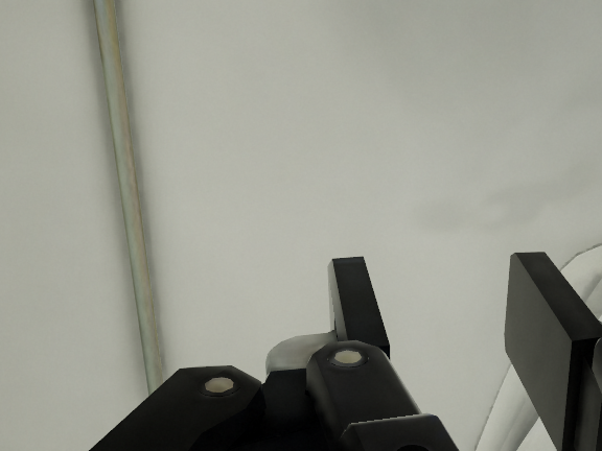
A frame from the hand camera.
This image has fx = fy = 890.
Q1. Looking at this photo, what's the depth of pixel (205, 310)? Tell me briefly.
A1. It's about 25.7 cm away.

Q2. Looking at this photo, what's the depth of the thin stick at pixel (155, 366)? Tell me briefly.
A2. It's about 25.6 cm away.

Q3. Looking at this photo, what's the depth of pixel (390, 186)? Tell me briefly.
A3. It's about 25.3 cm away.

